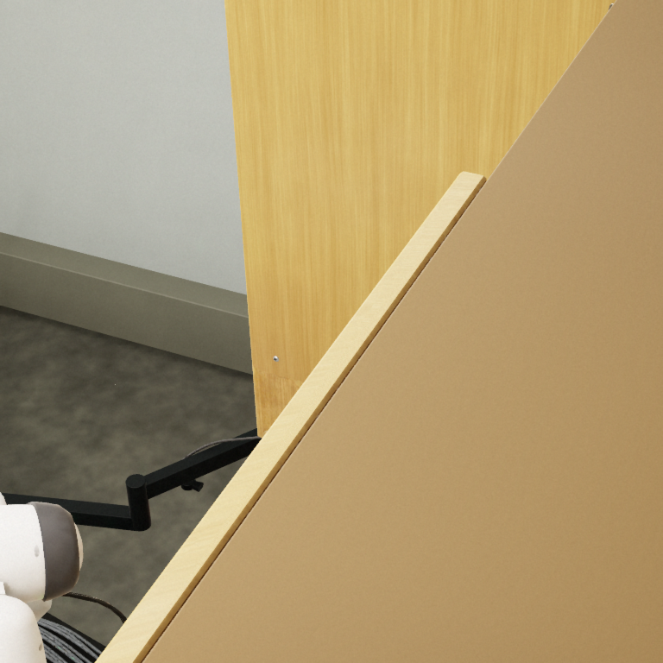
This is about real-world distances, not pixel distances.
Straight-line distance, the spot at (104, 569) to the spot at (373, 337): 291 cm.
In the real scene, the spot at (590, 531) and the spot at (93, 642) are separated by 178 cm, point to point.
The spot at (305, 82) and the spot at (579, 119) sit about 60 cm from each other.
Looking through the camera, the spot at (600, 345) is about 82 cm away.
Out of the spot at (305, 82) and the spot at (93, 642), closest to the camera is the spot at (305, 82).
